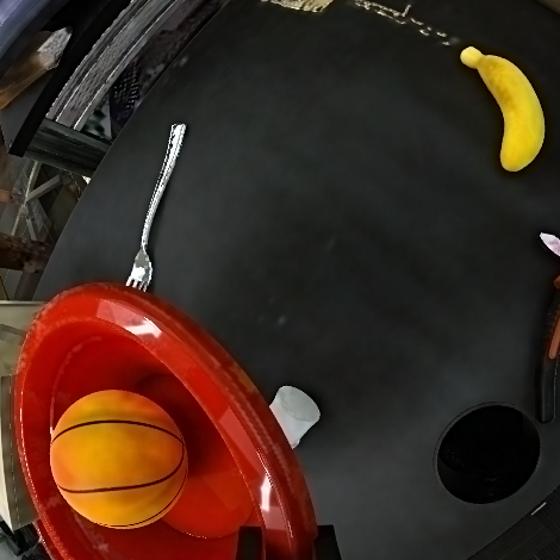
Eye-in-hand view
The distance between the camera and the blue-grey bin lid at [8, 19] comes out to 21.0 cm.
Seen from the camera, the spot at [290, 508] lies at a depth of 8.0 cm.
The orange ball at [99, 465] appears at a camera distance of 10.2 cm.
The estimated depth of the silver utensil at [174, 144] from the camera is 28.9 cm.
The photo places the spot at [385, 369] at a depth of 21.2 cm.
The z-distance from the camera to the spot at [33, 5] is 20.3 cm.
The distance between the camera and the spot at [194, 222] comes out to 27.6 cm.
